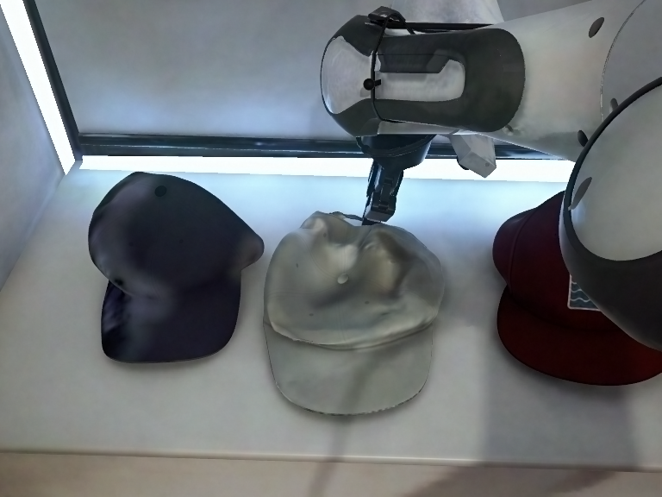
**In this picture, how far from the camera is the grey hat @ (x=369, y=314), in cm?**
about 71.9 cm

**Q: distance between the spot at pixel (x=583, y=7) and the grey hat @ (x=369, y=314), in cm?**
about 40.4 cm

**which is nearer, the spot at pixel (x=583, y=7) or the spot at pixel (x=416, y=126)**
the spot at pixel (x=583, y=7)

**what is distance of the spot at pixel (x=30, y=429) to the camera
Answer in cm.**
about 66.1 cm

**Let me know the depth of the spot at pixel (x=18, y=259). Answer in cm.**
about 84.6 cm

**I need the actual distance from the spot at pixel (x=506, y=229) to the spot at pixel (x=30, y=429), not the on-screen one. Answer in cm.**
about 54.6 cm

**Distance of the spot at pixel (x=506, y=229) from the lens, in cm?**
about 79.0 cm

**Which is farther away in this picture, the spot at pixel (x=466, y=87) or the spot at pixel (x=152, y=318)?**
the spot at pixel (x=152, y=318)

